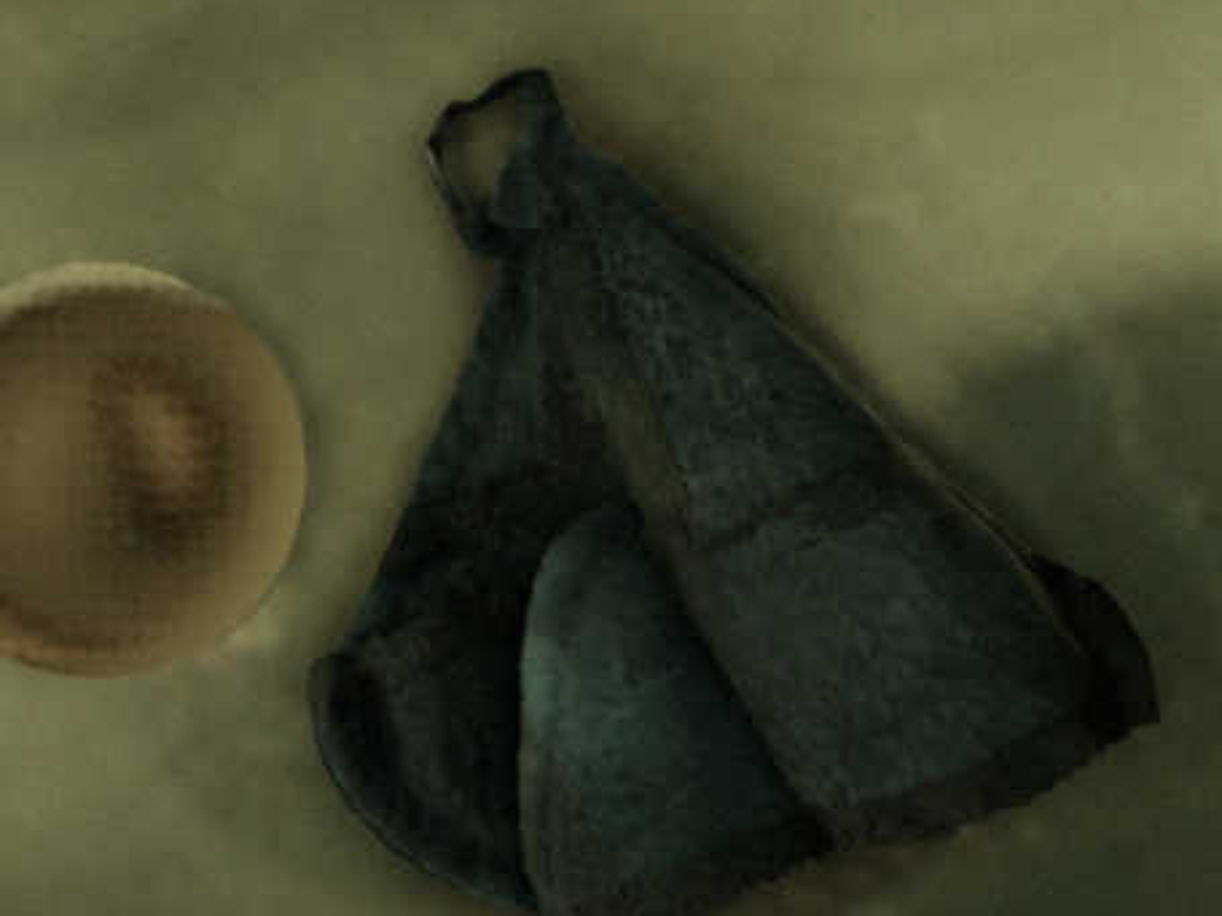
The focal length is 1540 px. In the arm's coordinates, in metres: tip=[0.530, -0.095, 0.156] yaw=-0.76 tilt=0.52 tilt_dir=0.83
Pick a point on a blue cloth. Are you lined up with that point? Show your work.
Blue cloth: at (576, 648)
Spot straight below the gripper: (708, 577)
Error right in the picture ≈ -0.032 m
Error up in the picture ≈ -0.019 m
Picture right, in the arm's axes = (cos(yaw), sin(yaw)) = (cos(-0.76), sin(-0.76)) = (0.725, -0.689)
Picture up, in the arm's axes = (-sin(yaw), cos(yaw)) = (0.689, 0.725)
Move = error right * picture right + error up * picture up = -0.032 * (0.725, -0.689) + (-0.019) * (0.689, 0.725) = (-0.036, 0.008) m
Goal = tip + move = (0.530, -0.095) + (-0.036, 0.008) = (0.494, -0.087) m
Distance to move = sqrt((-0.036)^2 + 0.008^2) = 0.037 m
Lined up (within 0.02 m)? 0.037 >= 0.02, so no
